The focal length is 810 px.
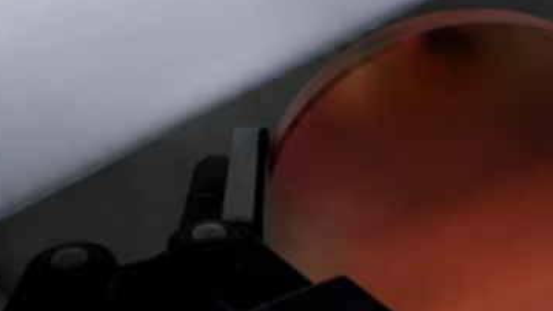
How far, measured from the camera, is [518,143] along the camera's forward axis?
0.460ft

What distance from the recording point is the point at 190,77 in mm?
43

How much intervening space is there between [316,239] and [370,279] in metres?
0.013

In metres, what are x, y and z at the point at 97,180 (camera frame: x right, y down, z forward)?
(-0.043, 0.006, 0.194)

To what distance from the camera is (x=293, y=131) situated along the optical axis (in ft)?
0.456

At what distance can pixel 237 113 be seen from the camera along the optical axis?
18.7 cm

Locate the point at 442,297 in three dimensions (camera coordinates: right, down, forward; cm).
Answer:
(3.1, 2.7, 15.4)

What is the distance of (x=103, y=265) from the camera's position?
10.6cm

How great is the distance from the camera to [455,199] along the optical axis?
0.476 feet

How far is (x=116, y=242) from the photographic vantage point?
20.1 cm

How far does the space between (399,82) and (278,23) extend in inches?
3.76

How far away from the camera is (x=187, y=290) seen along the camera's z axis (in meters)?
0.107

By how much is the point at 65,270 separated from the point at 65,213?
0.096 meters

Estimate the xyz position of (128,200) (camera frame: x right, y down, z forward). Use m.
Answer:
(-0.036, 0.011, 0.197)

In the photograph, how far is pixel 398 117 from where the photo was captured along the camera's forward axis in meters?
0.138

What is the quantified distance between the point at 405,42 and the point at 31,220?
0.110 m

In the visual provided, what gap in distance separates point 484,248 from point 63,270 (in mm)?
79
